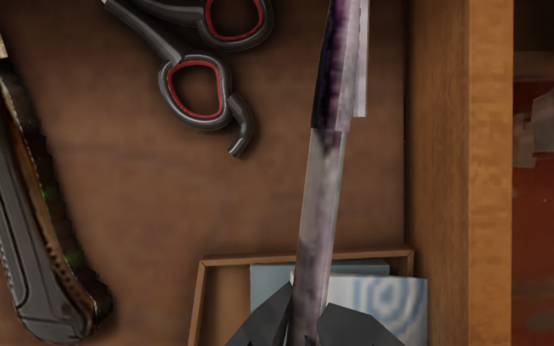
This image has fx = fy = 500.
Q1. depth from camera for the purple capped pen near <309, 273>
I need it in cm. Round it. Say it as you would aloud.
A1. eleven centimetres

Q2. Guess how far the scissors near <139, 21> is from the lens. I need it in cm. Round it. Say it as you would aloud.
A2. twenty-three centimetres

Q3. which one is more distant the surface at <190, 40> or the surface at <462, 9>
A3. the surface at <190, 40>

